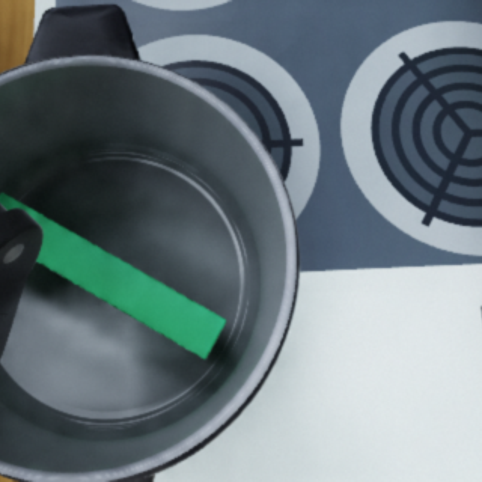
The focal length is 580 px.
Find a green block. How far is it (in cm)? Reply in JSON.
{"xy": [62, 253], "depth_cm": 19.8}
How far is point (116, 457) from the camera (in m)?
0.171
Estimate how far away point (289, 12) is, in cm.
29.3
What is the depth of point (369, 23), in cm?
29.1
